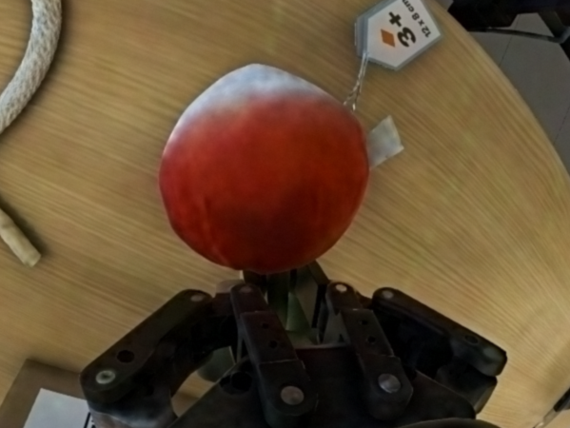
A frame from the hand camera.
Distance from the white rope at (21, 88) to point (248, 253)? (Unit: inches) Leave out the unit.
5.9

Find the distance between the white rope at (21, 88) and the camera. (Unit: inches) Leave out the unit.
5.2

Say which is nearer to the lens: point (166, 19) or point (286, 385).
point (286, 385)

